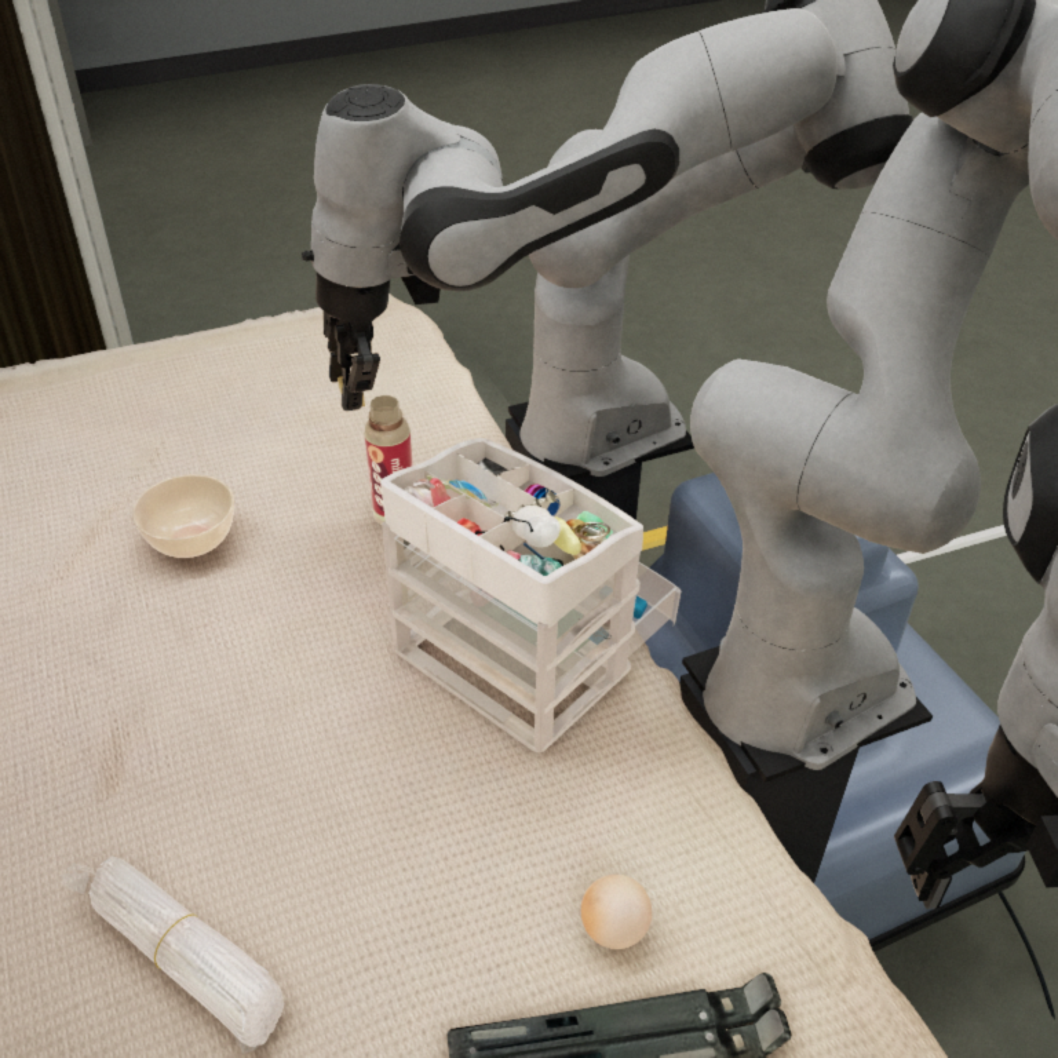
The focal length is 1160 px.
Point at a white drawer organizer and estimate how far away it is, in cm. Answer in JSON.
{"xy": [520, 638], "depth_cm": 109.0}
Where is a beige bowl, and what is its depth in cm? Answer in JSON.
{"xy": [174, 514], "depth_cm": 141.0}
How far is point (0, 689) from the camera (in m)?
1.22
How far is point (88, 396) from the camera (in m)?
1.62
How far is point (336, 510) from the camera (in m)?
1.44
